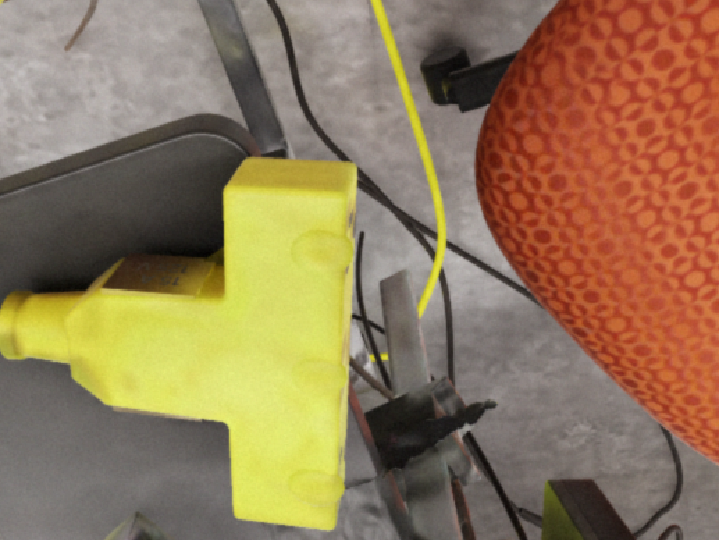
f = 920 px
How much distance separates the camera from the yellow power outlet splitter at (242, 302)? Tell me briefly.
Close to 24.5 centimeters.
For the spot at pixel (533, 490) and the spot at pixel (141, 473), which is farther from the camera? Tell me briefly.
The spot at pixel (533, 490) is further.
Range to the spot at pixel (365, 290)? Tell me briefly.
It's about 117.1 centimeters away.
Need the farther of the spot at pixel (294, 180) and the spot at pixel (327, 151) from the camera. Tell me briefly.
Farther: the spot at pixel (327, 151)
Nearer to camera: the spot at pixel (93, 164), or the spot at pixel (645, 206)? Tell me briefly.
Going with the spot at pixel (93, 164).
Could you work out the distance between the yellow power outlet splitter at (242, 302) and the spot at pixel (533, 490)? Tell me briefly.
The distance is about 118.3 centimeters.
